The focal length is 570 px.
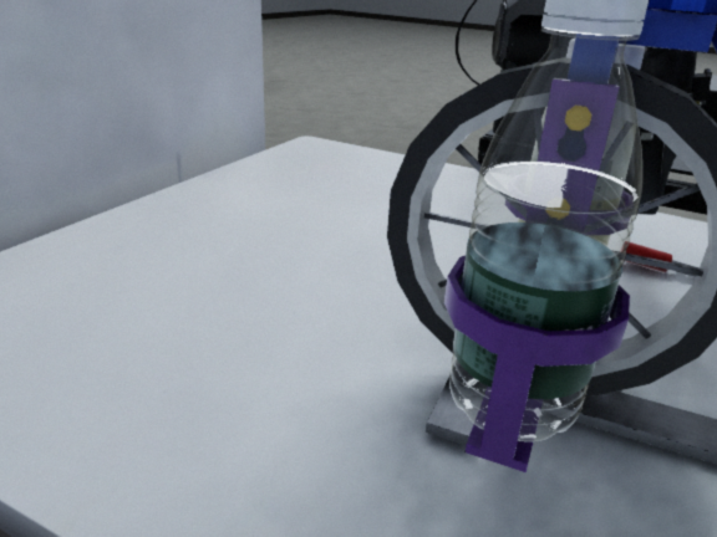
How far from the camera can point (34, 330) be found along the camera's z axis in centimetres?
37.4

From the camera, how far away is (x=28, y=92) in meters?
0.484

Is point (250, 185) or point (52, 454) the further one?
point (250, 185)

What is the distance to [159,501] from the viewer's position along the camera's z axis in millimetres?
261

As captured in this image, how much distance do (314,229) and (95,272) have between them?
18.8 centimetres

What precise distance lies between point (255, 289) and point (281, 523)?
20.8 cm

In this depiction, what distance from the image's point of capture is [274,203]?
0.586 meters

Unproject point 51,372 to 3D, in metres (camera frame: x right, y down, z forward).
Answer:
(-0.177, 0.060, 0.337)

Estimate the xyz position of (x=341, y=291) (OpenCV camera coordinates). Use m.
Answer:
(-0.013, 0.017, 0.435)

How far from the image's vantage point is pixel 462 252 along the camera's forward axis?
50.4cm

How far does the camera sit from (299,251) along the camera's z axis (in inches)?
19.33

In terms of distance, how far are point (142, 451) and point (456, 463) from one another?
15.6cm

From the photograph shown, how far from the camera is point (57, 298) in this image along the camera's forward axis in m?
0.408

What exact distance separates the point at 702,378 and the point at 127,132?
547 mm

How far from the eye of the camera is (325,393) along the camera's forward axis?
1.086 ft

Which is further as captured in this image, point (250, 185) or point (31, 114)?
point (250, 185)
